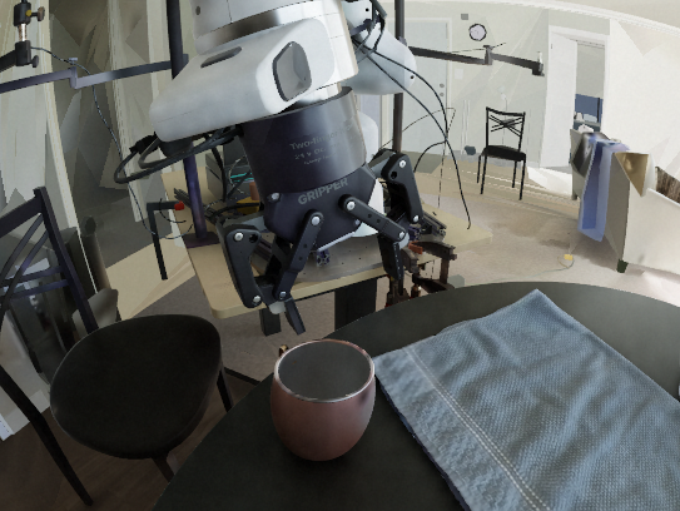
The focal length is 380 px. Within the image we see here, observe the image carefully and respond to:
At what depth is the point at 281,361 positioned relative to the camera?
12.91 inches

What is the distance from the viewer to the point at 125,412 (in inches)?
27.00

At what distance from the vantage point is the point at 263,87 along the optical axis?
12.9 centimetres

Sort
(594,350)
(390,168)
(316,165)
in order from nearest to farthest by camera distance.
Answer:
1. (316,165)
2. (390,168)
3. (594,350)

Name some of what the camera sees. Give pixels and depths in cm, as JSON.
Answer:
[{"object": "blue towel", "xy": [555, 440], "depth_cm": 32.0}, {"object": "copper mug", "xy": [328, 410], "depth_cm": 28.3}, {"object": "chair", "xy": [170, 358], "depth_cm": 85.3}]

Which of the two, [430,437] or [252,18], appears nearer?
[252,18]

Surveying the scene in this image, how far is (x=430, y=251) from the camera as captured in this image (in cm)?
74.9

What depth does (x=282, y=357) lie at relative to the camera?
328mm

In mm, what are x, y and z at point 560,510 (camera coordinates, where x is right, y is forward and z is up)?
(205, 249, -230)

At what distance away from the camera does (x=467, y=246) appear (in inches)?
33.28

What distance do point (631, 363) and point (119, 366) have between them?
1.051 meters

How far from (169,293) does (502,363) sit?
1962 millimetres

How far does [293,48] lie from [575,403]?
0.449m

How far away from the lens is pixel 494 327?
50.8 cm

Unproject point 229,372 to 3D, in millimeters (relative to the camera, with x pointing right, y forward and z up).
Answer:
(-450, 1454, -482)

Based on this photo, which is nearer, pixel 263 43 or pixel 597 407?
pixel 263 43

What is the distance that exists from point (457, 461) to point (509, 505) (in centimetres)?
6.9

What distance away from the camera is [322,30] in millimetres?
162
